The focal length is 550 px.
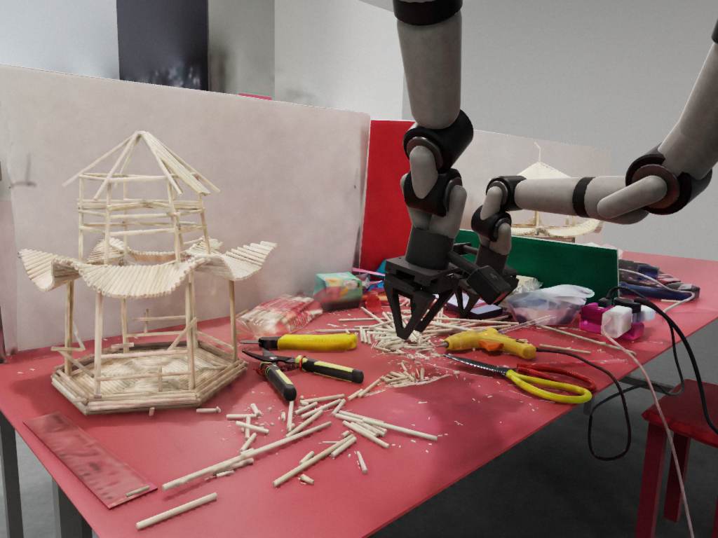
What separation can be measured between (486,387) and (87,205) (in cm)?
55.2

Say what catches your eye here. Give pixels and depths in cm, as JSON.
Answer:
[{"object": "scissors", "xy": [585, 391], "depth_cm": 69.3}, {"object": "dark glue gun cord", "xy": [590, 444], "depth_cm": 81.3}, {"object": "wooden stick pagoda model", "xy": [135, 380], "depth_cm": 68.8}, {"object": "clear red ruler", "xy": [104, 466], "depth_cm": 49.8}]

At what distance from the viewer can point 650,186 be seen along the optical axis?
2.342ft

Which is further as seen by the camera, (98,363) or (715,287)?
(715,287)

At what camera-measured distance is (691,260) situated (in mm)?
2028

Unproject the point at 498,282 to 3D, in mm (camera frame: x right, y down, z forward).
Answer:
(165, 16, 650)

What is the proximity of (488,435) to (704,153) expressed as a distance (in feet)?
1.429

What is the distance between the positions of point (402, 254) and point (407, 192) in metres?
0.639

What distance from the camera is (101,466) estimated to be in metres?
0.498

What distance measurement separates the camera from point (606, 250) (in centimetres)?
103.5

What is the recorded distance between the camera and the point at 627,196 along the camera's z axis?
747 mm

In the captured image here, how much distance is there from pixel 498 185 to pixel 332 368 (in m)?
0.459

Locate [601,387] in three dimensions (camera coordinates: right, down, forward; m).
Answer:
(0.325, 0.158, 0.735)

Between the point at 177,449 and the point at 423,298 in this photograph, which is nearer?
the point at 177,449

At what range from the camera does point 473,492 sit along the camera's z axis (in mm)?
1753

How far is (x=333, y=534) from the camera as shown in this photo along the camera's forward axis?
0.417 meters

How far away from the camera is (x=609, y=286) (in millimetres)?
1063

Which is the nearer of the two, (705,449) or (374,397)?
(374,397)
